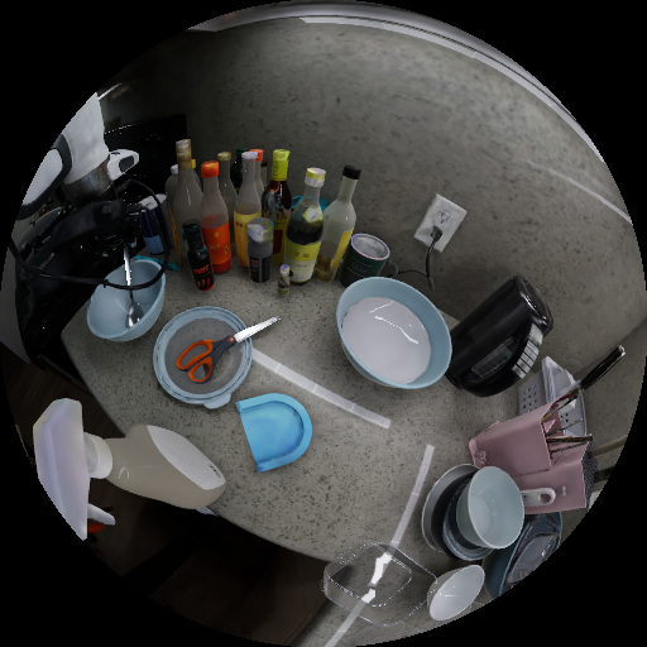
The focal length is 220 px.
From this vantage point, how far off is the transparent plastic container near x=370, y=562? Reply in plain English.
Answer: The transparent plastic container near x=370, y=562 sits 20 cm from the camera.
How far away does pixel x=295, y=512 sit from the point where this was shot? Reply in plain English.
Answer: The distance from the camera to pixel x=295, y=512 is 25 cm.
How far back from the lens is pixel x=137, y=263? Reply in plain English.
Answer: From the look of it, pixel x=137, y=263 is 34 cm from the camera.
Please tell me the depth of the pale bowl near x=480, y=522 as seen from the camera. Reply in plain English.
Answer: The camera depth at the pale bowl near x=480, y=522 is 20 cm.
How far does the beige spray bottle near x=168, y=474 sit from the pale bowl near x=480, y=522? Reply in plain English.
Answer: The distance of the pale bowl near x=480, y=522 from the beige spray bottle near x=168, y=474 is about 45 cm.
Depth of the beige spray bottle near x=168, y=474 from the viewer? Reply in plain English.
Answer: From the viewpoint of this photo, the beige spray bottle near x=168, y=474 is 13 cm away.
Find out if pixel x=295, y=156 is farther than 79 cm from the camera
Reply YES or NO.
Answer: NO
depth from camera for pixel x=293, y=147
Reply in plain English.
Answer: From where the picture was taken, pixel x=293, y=147 is about 38 cm away.
